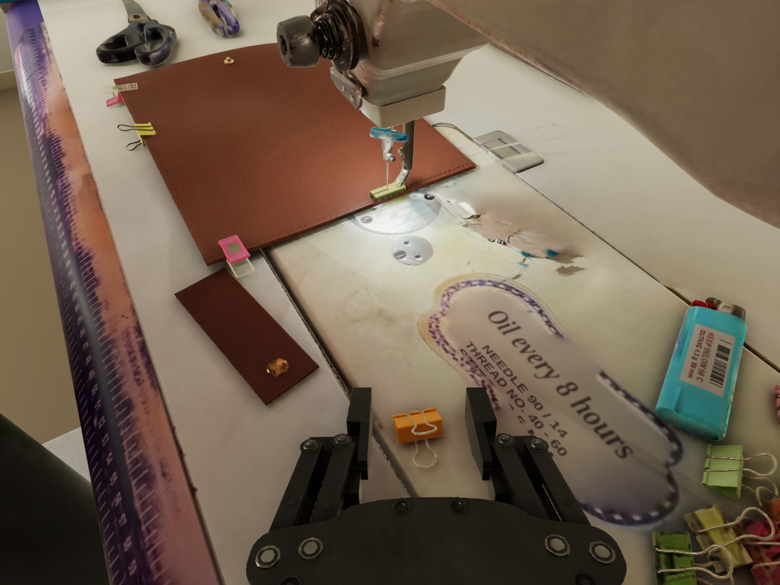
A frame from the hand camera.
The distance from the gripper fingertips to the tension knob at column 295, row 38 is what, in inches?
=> I estimate 5.7 in.
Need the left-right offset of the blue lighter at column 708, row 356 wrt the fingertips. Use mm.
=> About 134 mm to the right, I think.
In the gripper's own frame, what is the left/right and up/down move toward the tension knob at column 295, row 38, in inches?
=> It's 1.8 in to the left and 5.0 in up.
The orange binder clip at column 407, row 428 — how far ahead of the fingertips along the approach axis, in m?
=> 0.006 m more.
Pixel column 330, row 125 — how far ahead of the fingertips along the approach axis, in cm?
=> I'd say 24.0 cm.
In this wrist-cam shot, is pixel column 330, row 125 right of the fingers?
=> No.
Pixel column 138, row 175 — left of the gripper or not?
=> Yes.
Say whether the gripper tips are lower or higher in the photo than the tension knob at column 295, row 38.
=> The gripper tips are lower in the photo.
